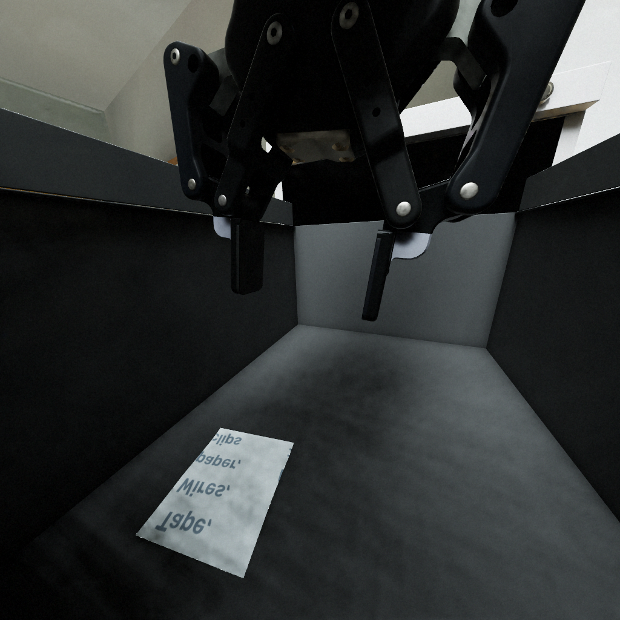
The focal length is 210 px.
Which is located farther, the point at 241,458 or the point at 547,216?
the point at 547,216

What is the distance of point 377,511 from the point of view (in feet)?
0.442

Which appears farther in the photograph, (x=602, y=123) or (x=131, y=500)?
(x=602, y=123)

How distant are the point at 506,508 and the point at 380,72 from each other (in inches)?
9.17

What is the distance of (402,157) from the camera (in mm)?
70

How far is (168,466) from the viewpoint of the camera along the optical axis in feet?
0.545

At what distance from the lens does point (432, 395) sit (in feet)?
0.764

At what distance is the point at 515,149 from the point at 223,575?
21.7cm

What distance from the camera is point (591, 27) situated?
0.402m

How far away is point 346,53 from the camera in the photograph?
0.215ft

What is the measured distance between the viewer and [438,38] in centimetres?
6.5

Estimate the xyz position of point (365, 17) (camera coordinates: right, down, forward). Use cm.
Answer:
(1.6, -8.5, 6.2)

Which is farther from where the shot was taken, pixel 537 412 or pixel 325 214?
pixel 325 214

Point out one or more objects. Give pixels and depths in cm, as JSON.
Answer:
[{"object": "paper label", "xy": [229, 495], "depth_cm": 14.3}]

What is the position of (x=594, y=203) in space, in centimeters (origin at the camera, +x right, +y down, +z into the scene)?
(22.0, -8.2, 16.4)

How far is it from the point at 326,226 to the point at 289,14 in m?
0.298

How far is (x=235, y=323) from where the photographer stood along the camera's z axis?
27.1cm

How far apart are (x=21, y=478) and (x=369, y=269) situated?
0.392m
